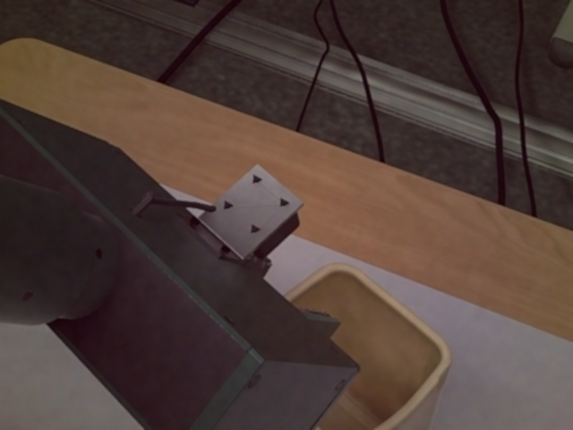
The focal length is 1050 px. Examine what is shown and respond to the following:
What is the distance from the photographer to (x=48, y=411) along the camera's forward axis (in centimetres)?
58.1

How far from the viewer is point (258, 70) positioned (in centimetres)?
164.3

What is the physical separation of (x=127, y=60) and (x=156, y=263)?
134.5 cm

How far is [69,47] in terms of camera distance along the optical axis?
5.428ft

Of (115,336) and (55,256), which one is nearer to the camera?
(55,256)

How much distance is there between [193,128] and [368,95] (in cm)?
86.9

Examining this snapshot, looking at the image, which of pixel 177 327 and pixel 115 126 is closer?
pixel 177 327

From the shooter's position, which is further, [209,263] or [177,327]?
[209,263]

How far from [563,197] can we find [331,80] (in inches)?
15.32

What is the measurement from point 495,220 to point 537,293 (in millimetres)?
61

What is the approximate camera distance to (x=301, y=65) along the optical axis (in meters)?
1.626

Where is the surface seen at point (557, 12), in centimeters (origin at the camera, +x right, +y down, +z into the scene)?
(45.5, -34.1, 176.2)

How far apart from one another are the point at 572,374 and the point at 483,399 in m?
0.057

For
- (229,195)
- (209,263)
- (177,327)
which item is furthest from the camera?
(229,195)

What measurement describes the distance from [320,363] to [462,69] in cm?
136.4

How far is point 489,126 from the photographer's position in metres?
1.566

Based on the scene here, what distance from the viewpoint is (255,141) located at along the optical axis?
0.737 m

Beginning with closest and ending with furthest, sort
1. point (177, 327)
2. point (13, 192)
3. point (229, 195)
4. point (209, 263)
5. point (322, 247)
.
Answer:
point (13, 192) < point (177, 327) < point (209, 263) < point (229, 195) < point (322, 247)

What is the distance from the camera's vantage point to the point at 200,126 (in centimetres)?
74.3

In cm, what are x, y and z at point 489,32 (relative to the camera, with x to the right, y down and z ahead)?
(33.3, -29.9, 172.3)

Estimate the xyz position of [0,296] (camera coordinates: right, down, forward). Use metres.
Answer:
(-0.080, 0.023, 0.294)

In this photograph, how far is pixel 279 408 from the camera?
13.99 inches

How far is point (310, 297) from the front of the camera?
0.521 meters
